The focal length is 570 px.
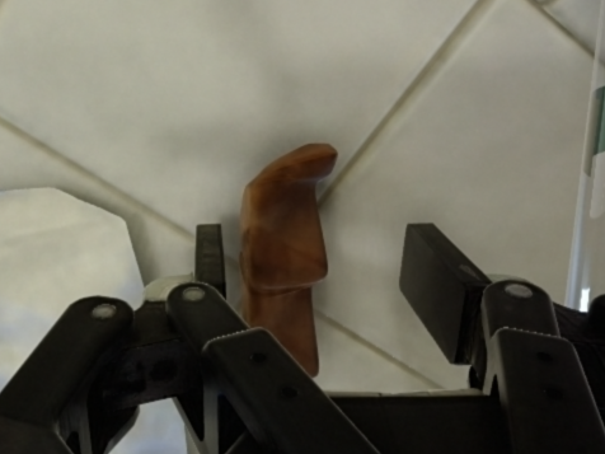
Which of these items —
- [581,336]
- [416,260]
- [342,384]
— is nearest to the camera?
[581,336]

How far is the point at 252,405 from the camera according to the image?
0.083m

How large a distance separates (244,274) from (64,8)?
9.1cm

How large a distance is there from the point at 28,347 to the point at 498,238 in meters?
0.156

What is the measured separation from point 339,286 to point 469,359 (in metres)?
0.063

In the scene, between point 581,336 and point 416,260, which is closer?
point 581,336

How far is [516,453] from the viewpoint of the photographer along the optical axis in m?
0.082

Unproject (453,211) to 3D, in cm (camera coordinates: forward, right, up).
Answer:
(19.4, 4.6, 0.5)

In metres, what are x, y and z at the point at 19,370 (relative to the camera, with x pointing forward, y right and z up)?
(0.089, -0.048, -0.025)

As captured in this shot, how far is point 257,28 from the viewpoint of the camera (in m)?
0.158

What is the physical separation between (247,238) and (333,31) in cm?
6.3

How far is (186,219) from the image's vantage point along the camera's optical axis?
0.176 meters

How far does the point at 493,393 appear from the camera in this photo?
10.8 cm

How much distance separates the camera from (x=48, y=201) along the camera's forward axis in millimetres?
158

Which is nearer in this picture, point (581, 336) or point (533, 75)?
point (581, 336)

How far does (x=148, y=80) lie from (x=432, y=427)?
116 millimetres

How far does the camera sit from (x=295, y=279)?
161 millimetres

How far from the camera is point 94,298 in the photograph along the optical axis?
112mm

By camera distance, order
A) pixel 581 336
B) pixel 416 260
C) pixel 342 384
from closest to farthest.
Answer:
pixel 581 336 < pixel 416 260 < pixel 342 384

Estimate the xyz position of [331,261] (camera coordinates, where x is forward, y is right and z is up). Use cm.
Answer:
(19.3, 0.8, -1.1)

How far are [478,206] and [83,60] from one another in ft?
0.427

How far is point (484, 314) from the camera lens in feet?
0.409
